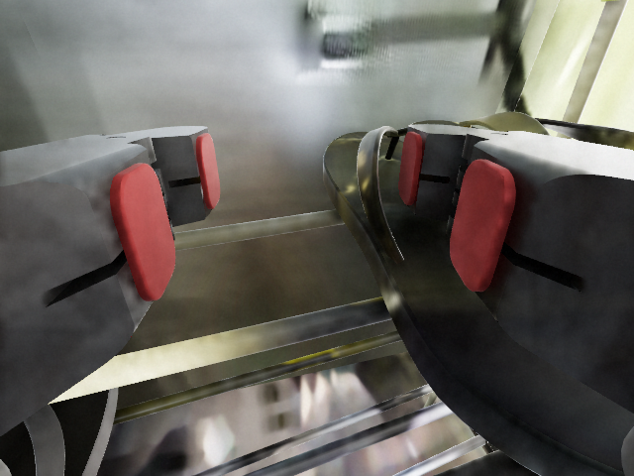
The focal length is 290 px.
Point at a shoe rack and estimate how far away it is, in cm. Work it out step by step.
Pixel: (153, 365)
Endpoints: (213, 334), (220, 361)
Apparent size = sqrt((220 - 213)**2 + (361 - 334)**2) = 28 px
True size ~ 1.2 cm
Depth = focal length * true size / apparent size = 290 * 1.2 / 28 = 12.4 cm
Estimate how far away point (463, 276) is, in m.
0.086
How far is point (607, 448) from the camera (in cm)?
7.5
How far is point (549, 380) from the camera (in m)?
0.089
